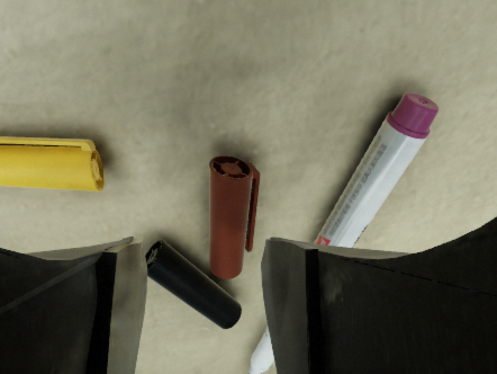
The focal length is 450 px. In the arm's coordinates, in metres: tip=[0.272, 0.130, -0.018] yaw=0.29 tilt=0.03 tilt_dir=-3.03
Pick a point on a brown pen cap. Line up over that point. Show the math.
Brown pen cap: at (236, 225)
Where the gripper would land: (205, 177)
Error right in the image: about 0.009 m
Error up in the image: about -0.009 m
Image right, in the arm's axes = (cos(yaw), sin(yaw)) = (cos(0.29), sin(0.29)) = (0.958, 0.286)
Image up, in the arm's axes = (-sin(yaw), cos(yaw)) = (-0.286, 0.958)
Move = error right * image right + error up * image up = 0.009 * (0.958, 0.286) + (-0.009) * (-0.286, 0.958) = (0.011, -0.006) m
Goal = tip + move = (0.272, 0.130) + (0.011, -0.006) = (0.283, 0.124) m
Distance to move = sqrt(0.011^2 + (-0.006)^2) = 0.013 m
Already lined up (within 0.02 m)? 0.013 < 0.02, so yes
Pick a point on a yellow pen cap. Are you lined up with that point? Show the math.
Yellow pen cap: at (52, 170)
Where the gripper would land: (205, 177)
Error right in the image: about -0.040 m
Error up in the image: about 0.010 m
Image right, in the arm's axes = (cos(yaw), sin(yaw)) = (cos(0.29), sin(0.29)) = (0.958, 0.286)
Image up, in the arm's axes = (-sin(yaw), cos(yaw)) = (-0.286, 0.958)
Move = error right * image right + error up * image up = -0.040 * (0.958, 0.286) + 0.010 * (-0.286, 0.958) = (-0.041, -0.002) m
Goal = tip + move = (0.272, 0.130) + (-0.041, -0.002) = (0.231, 0.128) m
Distance to move = sqrt((-0.041)^2 + (-0.002)^2) = 0.041 m
Lined up (within 0.02 m)? 0.041 >= 0.02, so no
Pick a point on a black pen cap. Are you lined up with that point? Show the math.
Black pen cap: at (196, 292)
Where the gripper would land: (205, 177)
Error right in the image: about -0.002 m
Error up in the image: about -0.039 m
Image right, in the arm's axes = (cos(yaw), sin(yaw)) = (cos(0.29), sin(0.29)) = (0.958, 0.286)
Image up, in the arm's axes = (-sin(yaw), cos(yaw)) = (-0.286, 0.958)
Move = error right * image right + error up * image up = -0.002 * (0.958, 0.286) + (-0.039) * (-0.286, 0.958) = (0.009, -0.038) m
Goal = tip + move = (0.272, 0.130) + (0.009, -0.038) = (0.281, 0.092) m
Distance to move = sqrt(0.009^2 + (-0.038)^2) = 0.039 m
Lined up (within 0.02 m)? 0.039 >= 0.02, so no
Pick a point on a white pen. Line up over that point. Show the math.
White pen: at (396, 154)
Where the gripper would land: (205, 177)
Error right in the image: about 0.049 m
Error up in the image: about 0.016 m
Image right, in the arm's axes = (cos(yaw), sin(yaw)) = (cos(0.29), sin(0.29)) = (0.958, 0.286)
Image up, in the arm's axes = (-sin(yaw), cos(yaw)) = (-0.286, 0.958)
Move = error right * image right + error up * image up = 0.049 * (0.958, 0.286) + 0.016 * (-0.286, 0.958) = (0.042, 0.029) m
Goal = tip + move = (0.272, 0.130) + (0.042, 0.029) = (0.314, 0.159) m
Distance to move = sqrt(0.042^2 + 0.029^2) = 0.051 m
Already lined up (within 0.02 m)? 0.051 >= 0.02, so no
